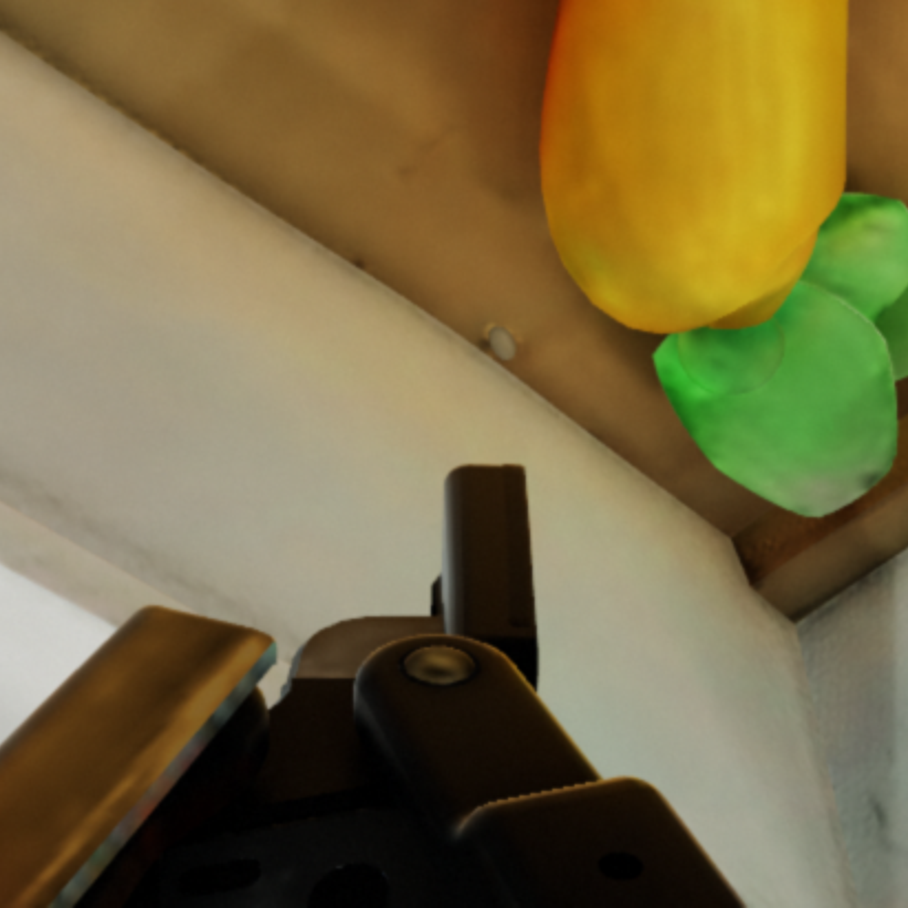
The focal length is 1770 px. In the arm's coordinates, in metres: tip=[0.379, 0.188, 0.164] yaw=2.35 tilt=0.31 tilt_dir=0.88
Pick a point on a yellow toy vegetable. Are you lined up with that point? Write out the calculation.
Yellow toy vegetable: pixel (725, 173)
Spot straight below the gripper: (697, 190)
Gap right in the picture: about 0.004 m
Gap up in the picture: about 0.002 m
Picture right, in the arm's axes = (cos(yaw), sin(yaw)) = (cos(2.35), sin(2.35)) = (-0.703, 0.711)
Picture up, in the arm's axes = (-sin(yaw), cos(yaw)) = (-0.711, -0.703)
Move = gap right * picture right + gap up * picture up = 0.004 * (-0.703, 0.711) + 0.002 * (-0.711, -0.703) = (-0.004, 0.001) m
Target = tip + move = (0.379, 0.188) + (-0.004, 0.001) = (0.375, 0.189) m
Distance to move = sqrt((-0.004)^2 + 0.001^2) = 0.004 m
Lined up (within 0.02 m)? 0.004 < 0.02, so yes
